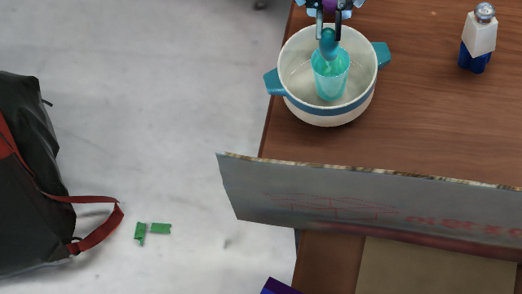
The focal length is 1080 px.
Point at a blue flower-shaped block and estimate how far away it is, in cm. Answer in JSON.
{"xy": [463, 53], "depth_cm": 136.7}
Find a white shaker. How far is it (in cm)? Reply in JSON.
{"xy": [475, 32], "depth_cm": 131.7}
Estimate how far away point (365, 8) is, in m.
1.448
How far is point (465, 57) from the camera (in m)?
1.372
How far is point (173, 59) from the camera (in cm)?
233.4
